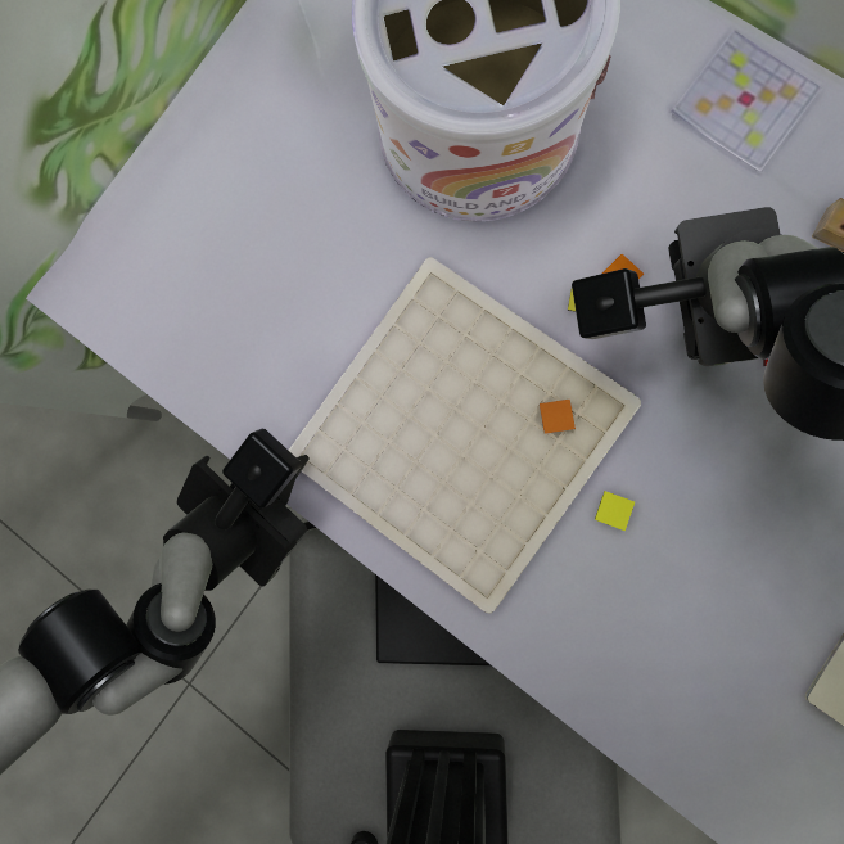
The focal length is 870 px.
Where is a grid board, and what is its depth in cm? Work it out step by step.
Location: (479, 384)
Opposite edges: (355, 357), (567, 508)
Size in pixels = √((567 - 355)² + (508 - 357)²) = 260 px
Actual size ≈ 22.3 cm
Depth = focal length × actual size / size in pixels = 870 × 22.3 / 260 = 74.6 cm
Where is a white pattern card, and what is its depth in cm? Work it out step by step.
Location: (753, 91)
Opposite edges: (704, 69), (790, 130)
Size in pixels = √((790 - 704)² + (130 - 69)²) = 105 px
Actual size ≈ 9.0 cm
Depth = focal length × actual size / size in pixels = 870 × 9.0 / 105 = 74.6 cm
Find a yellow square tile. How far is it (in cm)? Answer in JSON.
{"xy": [609, 514], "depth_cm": 72.8}
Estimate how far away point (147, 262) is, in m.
0.824
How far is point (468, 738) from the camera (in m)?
1.203
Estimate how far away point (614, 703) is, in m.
0.714
